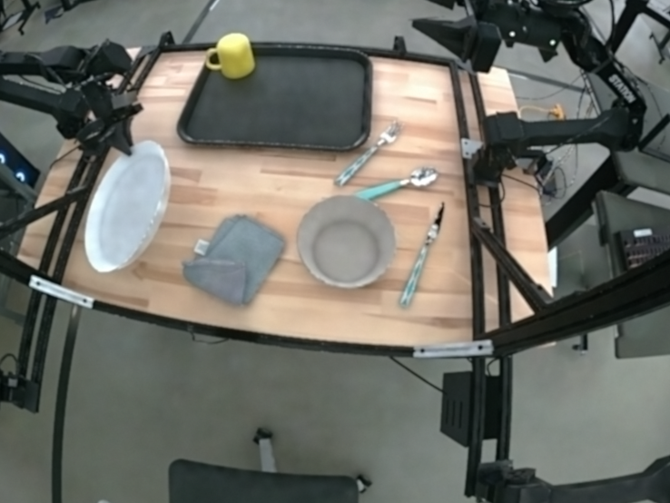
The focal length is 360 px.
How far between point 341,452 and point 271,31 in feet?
8.159

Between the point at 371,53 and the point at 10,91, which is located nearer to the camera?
the point at 10,91

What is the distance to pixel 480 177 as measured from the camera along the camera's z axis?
665mm

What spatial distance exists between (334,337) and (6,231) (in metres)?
0.632

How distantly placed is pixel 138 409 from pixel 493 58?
5.472 ft

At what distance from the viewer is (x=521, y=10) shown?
1.044ft

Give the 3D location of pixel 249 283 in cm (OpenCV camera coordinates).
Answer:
(-15.4, 5.9, 62.6)

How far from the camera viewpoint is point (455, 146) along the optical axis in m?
0.744

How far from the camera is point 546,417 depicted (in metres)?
1.282

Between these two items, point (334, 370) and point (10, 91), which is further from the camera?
point (334, 370)

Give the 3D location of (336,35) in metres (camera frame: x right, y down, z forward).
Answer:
(0.001, -1.435, 2.069)

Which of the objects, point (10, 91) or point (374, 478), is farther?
point (374, 478)

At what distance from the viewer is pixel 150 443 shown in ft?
4.038

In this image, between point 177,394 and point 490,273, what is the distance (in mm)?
1297

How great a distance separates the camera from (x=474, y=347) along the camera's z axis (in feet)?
1.692

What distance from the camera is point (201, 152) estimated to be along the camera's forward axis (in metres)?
0.729

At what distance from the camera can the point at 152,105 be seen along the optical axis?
780 millimetres
